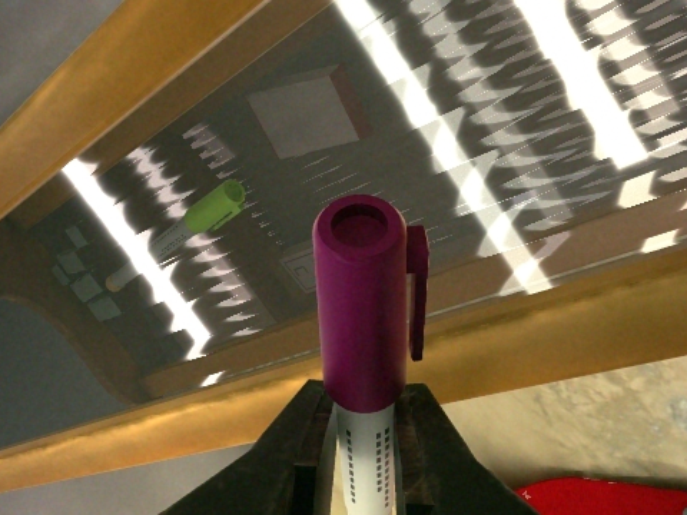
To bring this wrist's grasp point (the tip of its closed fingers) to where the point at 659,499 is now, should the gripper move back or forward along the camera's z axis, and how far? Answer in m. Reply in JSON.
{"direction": "forward", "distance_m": 0.419}

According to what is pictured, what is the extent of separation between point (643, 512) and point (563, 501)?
0.06 meters

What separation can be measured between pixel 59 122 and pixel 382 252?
0.380 feet

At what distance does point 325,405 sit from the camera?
131 mm

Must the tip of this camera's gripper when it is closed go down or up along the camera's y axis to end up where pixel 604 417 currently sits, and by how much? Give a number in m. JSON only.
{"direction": "down", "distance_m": 0.086}

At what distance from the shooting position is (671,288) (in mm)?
133

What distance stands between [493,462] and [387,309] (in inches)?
22.34

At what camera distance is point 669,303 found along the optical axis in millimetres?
134

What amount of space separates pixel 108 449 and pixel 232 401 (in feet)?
0.25

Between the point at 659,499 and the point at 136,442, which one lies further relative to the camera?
the point at 659,499

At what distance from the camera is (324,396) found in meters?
0.14

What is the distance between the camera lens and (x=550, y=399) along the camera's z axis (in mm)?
581

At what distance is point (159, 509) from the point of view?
2.420 ft

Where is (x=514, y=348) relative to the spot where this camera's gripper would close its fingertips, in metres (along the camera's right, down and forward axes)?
(0.027, -0.002, 0.014)

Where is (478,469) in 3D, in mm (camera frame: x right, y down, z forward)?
(16, 25, 102)

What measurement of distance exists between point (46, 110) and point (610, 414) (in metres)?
0.46

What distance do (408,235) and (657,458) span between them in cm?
50.8

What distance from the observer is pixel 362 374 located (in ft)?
0.40

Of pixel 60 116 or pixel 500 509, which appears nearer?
pixel 500 509

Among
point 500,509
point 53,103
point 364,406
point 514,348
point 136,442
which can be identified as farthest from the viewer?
point 136,442

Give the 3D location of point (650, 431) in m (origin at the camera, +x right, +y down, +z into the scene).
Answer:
(0.197, 0.111, 0.550)

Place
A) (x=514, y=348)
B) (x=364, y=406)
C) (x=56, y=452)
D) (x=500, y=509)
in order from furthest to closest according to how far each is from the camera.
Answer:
(x=56, y=452) → (x=514, y=348) → (x=364, y=406) → (x=500, y=509)

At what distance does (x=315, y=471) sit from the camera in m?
0.10

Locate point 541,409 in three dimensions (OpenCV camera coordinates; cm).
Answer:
(13.6, 10.5, 59.1)

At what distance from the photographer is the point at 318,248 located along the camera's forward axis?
106 millimetres

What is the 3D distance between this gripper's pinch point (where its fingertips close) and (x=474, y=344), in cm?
2.8

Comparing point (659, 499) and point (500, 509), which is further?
point (659, 499)
